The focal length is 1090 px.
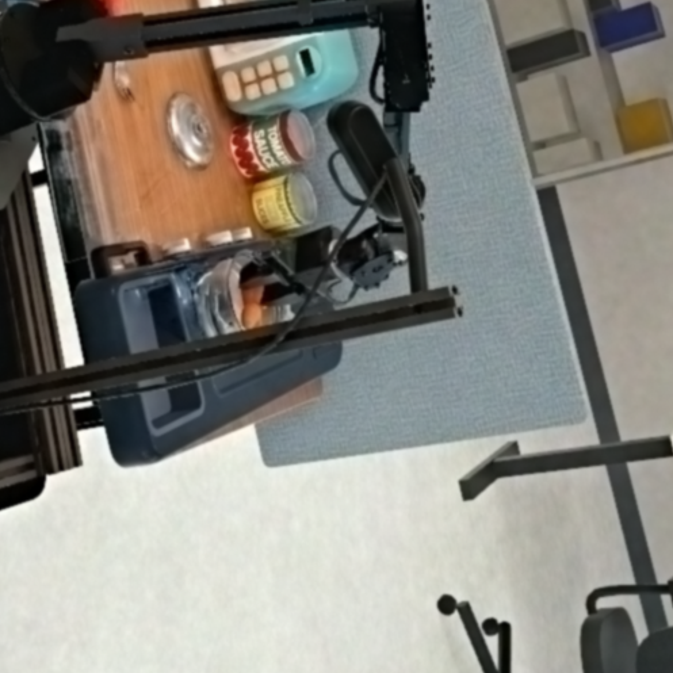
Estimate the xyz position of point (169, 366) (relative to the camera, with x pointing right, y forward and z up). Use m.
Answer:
(-0.116, 0.760, -0.021)

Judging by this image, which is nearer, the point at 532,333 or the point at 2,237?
the point at 2,237

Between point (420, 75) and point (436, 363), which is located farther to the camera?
point (436, 363)

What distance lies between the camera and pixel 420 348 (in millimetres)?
1378

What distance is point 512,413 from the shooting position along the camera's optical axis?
4.412ft

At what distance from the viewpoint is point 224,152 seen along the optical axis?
1299mm

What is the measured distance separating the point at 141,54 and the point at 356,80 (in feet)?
1.91

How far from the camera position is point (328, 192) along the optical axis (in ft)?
4.58

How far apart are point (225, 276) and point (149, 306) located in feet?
0.27

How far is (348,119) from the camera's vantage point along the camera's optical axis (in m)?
0.71

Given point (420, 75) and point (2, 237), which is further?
point (2, 237)

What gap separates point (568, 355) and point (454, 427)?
0.17 m

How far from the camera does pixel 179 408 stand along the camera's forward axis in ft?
3.54

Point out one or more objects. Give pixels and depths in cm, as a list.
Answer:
- yellow pineapple can [294, 195]: 133.7 cm
- tomato sauce can [272, 136]: 129.0 cm
- silver pot lid [186, 130]: 120.1 cm

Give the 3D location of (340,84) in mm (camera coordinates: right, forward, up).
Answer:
(6, 1302, 303)

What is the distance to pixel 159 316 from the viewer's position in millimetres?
1074

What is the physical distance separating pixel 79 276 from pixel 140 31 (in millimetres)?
743

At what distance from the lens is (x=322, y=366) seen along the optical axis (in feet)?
4.37
